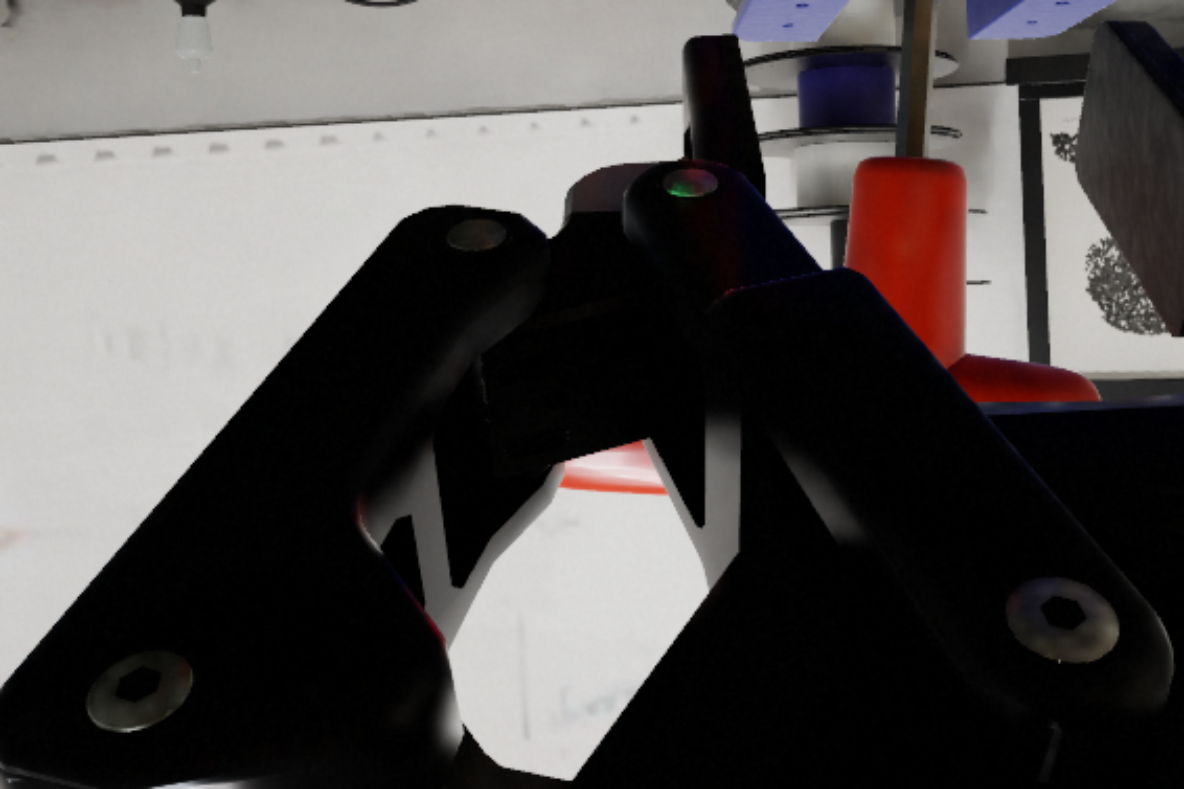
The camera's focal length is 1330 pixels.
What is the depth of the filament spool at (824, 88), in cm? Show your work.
Real size ≈ 6.8 cm
Edge pixels: (822, 50), (827, 131)
Size in the image = √((827 - 822)² + (131 - 50)²) = 81 px
Depth = focal length × real size / size in the image = 1330 × 6.8 / 81 = 111.7 cm
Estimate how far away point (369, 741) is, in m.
0.069
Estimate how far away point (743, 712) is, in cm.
7.3
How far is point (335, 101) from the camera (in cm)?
149.2
